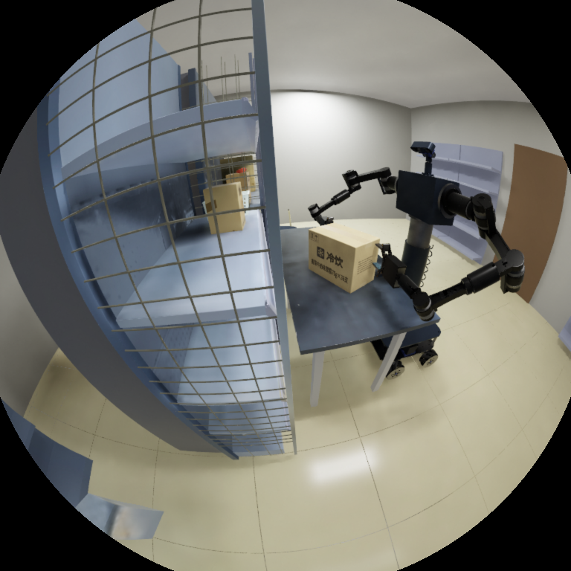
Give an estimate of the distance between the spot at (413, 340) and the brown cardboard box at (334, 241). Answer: Approx. 874 mm
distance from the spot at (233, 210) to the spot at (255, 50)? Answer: Approx. 191 mm
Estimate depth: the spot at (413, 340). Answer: Approx. 1152 mm
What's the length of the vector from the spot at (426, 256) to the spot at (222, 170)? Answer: Approx. 1425 mm
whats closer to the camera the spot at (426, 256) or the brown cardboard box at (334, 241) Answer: The brown cardboard box at (334, 241)
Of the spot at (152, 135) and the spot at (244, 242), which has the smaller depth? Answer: The spot at (152, 135)
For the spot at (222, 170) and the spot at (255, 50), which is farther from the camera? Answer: The spot at (222, 170)
